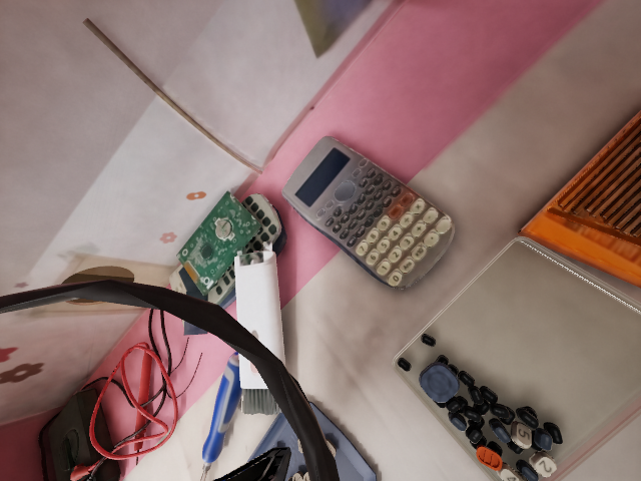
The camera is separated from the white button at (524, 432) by 120 millimetres.
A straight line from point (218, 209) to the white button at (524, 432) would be 292 millimetres long.
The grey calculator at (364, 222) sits 185 millimetres from the camera.
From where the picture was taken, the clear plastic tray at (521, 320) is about 137 millimetres away.
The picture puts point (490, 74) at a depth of 185 millimetres.
